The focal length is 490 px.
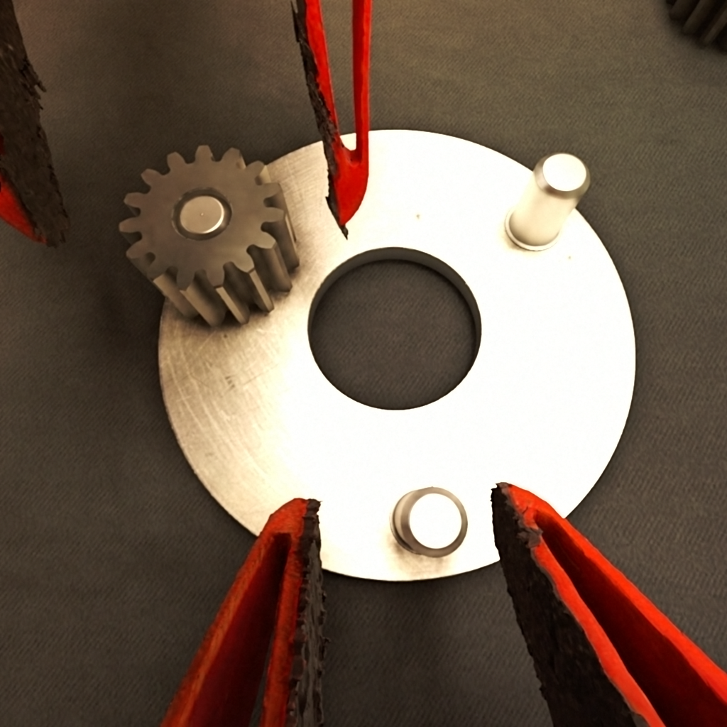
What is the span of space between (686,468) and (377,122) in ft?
0.483

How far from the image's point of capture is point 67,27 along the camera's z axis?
0.612 ft

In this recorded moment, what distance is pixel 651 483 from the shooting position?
0.444ft

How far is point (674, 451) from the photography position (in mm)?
138

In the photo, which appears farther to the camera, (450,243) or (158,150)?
(158,150)

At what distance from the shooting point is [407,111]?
17.3 centimetres

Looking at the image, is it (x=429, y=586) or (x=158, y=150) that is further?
(x=158, y=150)

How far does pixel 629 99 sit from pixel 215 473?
0.612ft

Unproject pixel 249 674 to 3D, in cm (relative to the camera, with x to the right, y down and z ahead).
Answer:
(-1.6, 4.3, 6.8)

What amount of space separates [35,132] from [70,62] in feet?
0.374

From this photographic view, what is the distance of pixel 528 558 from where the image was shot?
7.2 centimetres

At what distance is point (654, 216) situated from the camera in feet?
0.522

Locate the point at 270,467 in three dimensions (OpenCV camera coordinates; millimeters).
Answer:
(-25, 28, 130)

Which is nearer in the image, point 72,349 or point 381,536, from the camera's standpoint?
point 381,536

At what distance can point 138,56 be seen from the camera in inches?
7.16

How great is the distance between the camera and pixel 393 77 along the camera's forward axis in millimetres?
177

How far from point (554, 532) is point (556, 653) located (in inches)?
0.79

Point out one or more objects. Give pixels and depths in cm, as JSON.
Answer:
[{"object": "silver gear", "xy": [199, 276], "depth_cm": 12.1}]
